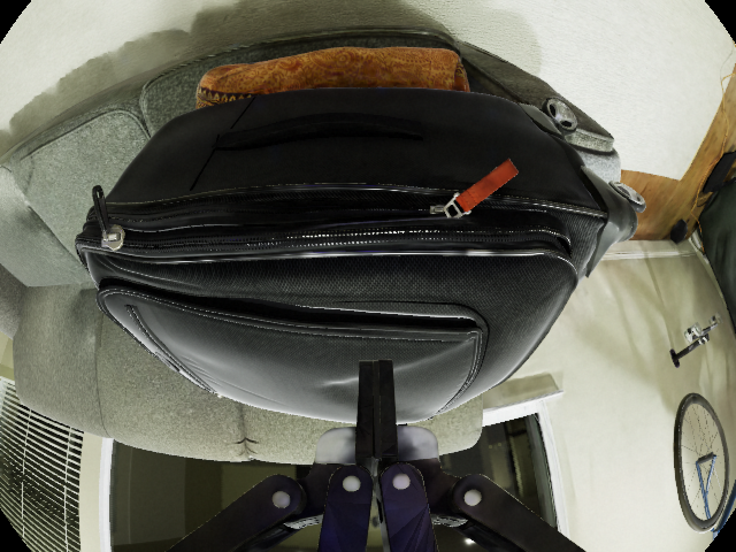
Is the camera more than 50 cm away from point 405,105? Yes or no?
no
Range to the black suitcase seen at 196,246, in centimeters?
16.1 cm
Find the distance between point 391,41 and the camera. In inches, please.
14.2 in
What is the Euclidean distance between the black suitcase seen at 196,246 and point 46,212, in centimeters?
84.7 cm
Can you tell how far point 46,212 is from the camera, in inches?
18.3 in
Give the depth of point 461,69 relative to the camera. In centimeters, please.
29.4 cm
